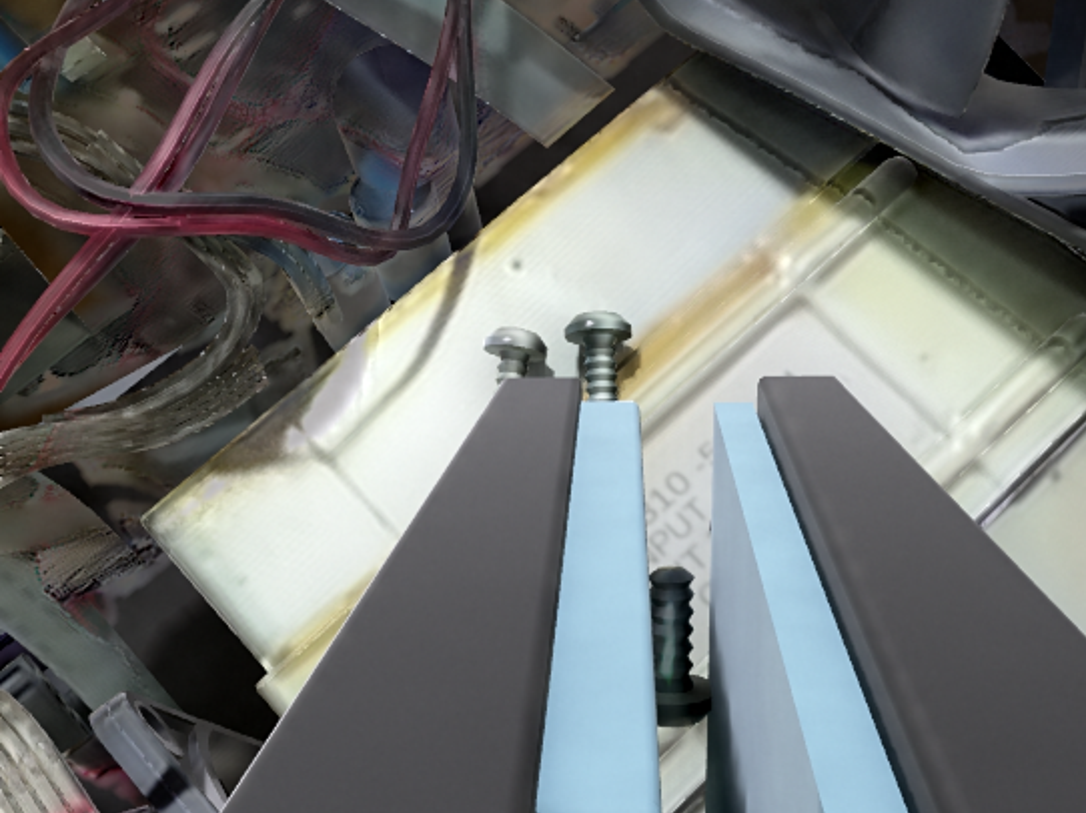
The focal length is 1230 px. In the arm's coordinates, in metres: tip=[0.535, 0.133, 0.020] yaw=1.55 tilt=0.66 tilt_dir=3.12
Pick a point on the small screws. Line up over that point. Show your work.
Small screws: at (594, 337)
Spot straight below the gripper: (657, 705)
Error right in the picture ≈ -0.005 m
Error up in the picture ≈ 0.029 m
Picture right, in the arm's axes = (cos(yaw), sin(yaw)) = (cos(1.55), sin(1.55)) = (0.021, 1.000)
Picture up, in the arm's axes = (-sin(yaw), cos(yaw)) = (-1.000, 0.021)
Move = error right · picture right + error up · picture up = -0.005 · (0.021, 1.000) + 0.029 · (-1.000, 0.021) = (-0.029, -0.004) m
New position = tip + move = (0.535, 0.133) + (-0.029, -0.004) = (0.506, 0.129) m
Length of the move = √((-0.029)² + (-0.004)²) = 0.029 m
Lined up before the move (within 0.02 m)? 0.029 ≥ 0.02, so no
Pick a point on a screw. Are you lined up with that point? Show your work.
Screw: at (521, 347)
Spot straight below the gripper: (657, 705)
Error right in the picture ≈ -0.011 m
Error up in the picture ≈ 0.028 m
Picture right, in the arm's axes = (cos(yaw), sin(yaw)) = (cos(1.55), sin(1.55)) = (0.021, 1.000)
Picture up, in the arm's axes = (-sin(yaw), cos(yaw)) = (-1.000, 0.021)
Move = error right · picture right + error up · picture up = -0.011 · (0.021, 1.000) + 0.028 · (-1.000, 0.021) = (-0.028, -0.010) m
New position = tip + move = (0.535, 0.133) + (-0.028, -0.010) = (0.507, 0.123) m
Length of the move = √((-0.028)² + (-0.010)²) = 0.030 m
Lined up (within 0.02 m)? 0.030 ≥ 0.02, so no
